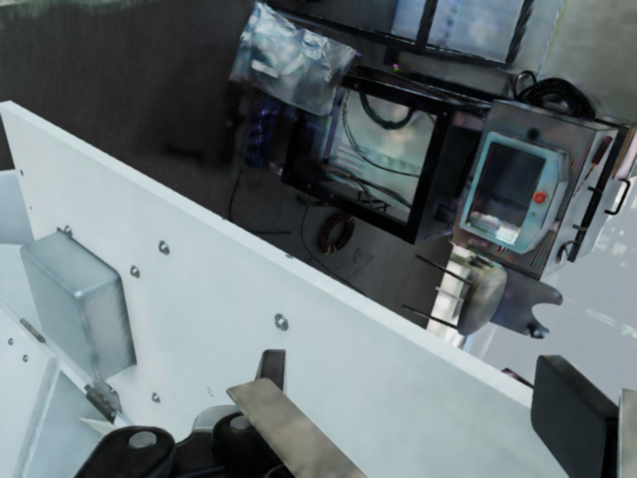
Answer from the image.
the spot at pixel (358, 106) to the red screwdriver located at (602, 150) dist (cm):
81.6
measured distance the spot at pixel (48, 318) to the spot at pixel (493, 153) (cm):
142.4
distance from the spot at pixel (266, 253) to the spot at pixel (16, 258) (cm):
60.0
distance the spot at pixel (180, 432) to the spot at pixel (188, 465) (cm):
34.4
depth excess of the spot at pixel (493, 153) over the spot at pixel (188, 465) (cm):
153.5
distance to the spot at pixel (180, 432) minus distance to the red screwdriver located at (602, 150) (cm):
-119.1
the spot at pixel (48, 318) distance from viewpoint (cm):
43.8
